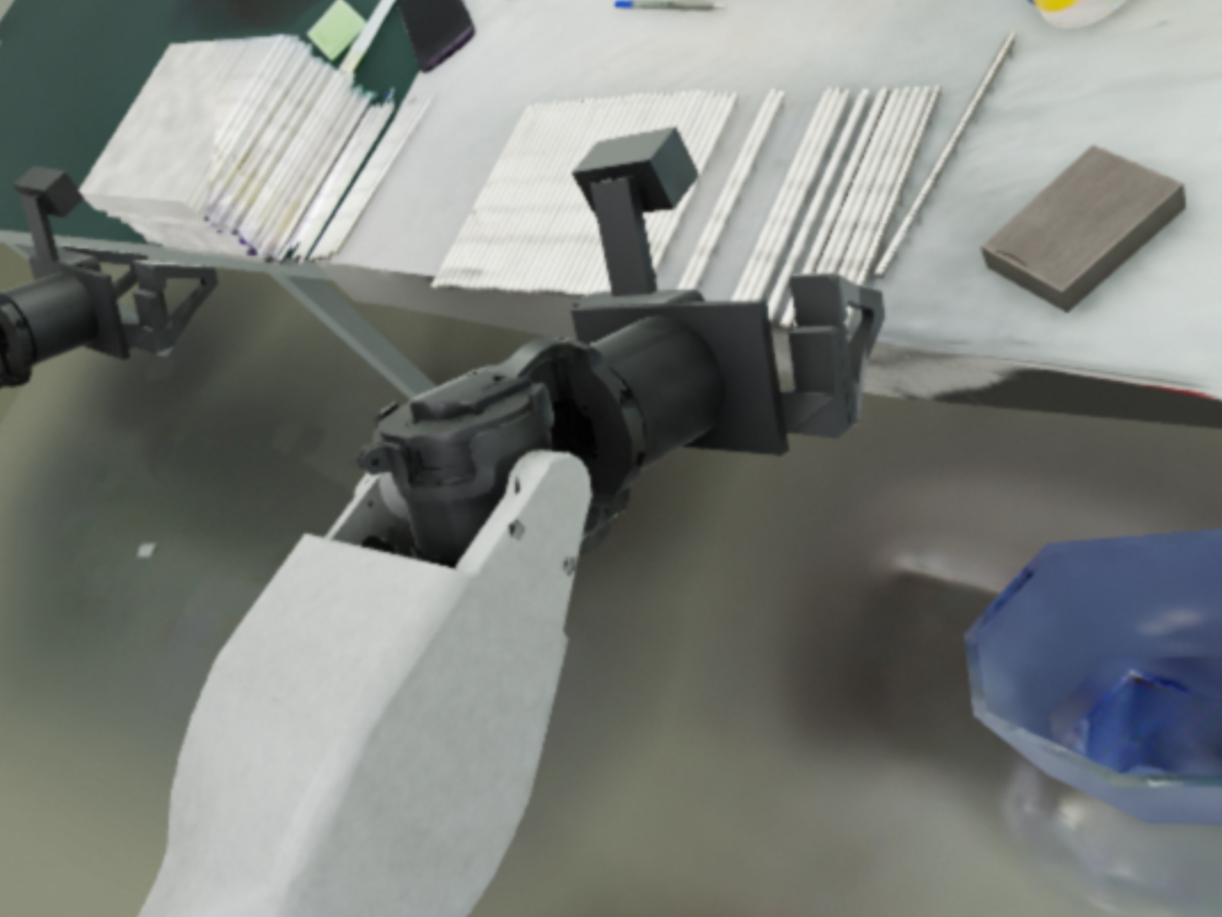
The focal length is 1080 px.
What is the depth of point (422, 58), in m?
1.284
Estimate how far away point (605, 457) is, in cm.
43.1
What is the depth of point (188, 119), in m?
1.255
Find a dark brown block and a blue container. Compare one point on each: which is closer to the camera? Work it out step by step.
Dark brown block: at (1074, 256), depth ≈ 70.0 cm
Blue container: at (1163, 685), depth ≈ 118.8 cm
Compare the depths: 70.0 < 118.8
Closer to the camera: dark brown block
